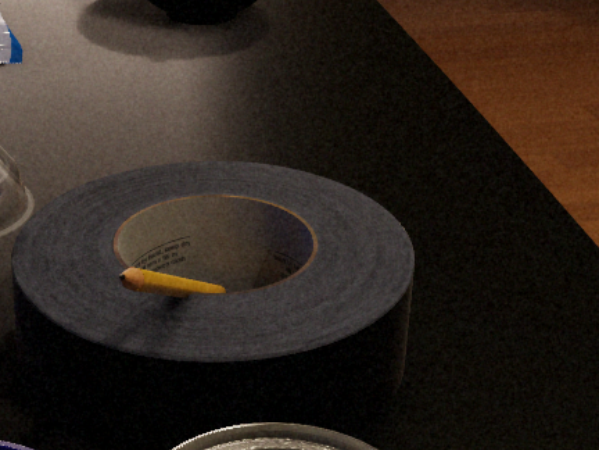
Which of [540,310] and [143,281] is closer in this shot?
[143,281]

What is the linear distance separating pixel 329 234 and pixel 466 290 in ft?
0.302

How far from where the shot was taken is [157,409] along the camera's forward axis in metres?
0.531

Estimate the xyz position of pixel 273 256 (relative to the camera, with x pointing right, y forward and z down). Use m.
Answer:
(-0.011, 0.626, 0.013)

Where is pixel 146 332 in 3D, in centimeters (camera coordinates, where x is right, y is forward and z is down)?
(-5.4, 53.2, 3.8)

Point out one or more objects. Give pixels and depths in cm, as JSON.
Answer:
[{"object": "yellow stick", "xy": [139, 275], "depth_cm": 46.9}]

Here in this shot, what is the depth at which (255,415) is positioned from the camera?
1.748 ft

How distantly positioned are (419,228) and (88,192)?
16.6 cm

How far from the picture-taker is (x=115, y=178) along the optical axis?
637 mm

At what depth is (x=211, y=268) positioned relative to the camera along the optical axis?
0.637 meters

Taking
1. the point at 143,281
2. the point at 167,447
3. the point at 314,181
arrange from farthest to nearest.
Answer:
the point at 314,181
the point at 167,447
the point at 143,281

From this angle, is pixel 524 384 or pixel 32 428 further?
pixel 524 384

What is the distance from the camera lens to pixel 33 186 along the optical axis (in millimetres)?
728

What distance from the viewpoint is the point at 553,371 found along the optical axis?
60.7 centimetres

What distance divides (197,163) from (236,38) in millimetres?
269

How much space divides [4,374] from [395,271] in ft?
0.516

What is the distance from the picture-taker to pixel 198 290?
563 millimetres

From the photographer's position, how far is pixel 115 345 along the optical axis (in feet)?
1.724
